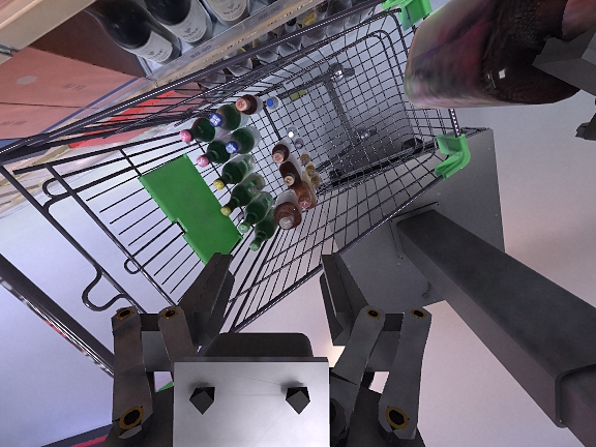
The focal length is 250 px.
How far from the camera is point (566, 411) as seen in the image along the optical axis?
40.0 cm

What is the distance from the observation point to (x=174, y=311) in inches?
4.23

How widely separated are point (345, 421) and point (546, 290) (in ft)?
2.027

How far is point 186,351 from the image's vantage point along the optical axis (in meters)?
0.088

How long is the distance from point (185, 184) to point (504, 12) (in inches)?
23.17

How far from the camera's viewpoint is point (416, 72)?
0.793ft

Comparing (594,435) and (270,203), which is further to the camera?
(270,203)

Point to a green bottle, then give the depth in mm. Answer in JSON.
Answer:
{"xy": [231, 172], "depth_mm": 667}

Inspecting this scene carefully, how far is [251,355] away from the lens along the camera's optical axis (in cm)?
5.0

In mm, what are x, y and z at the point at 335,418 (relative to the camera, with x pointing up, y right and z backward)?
(-53, 10, -69)

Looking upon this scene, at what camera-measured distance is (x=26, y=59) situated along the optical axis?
0.321m

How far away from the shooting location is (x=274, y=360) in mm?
45

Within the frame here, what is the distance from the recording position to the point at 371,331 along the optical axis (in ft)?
0.330

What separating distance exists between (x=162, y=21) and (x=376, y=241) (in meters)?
0.838

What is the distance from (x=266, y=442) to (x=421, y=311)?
0.295 ft

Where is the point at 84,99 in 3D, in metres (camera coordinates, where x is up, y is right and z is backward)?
(0.260, -0.453, -0.515)

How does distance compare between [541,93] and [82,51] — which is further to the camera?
[82,51]

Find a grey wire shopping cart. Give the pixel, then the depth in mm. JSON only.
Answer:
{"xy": [191, 202], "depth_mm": 596}

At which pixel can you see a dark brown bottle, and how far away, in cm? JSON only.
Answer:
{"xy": [288, 173], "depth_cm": 65.9}

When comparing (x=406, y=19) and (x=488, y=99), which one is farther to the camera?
(x=406, y=19)
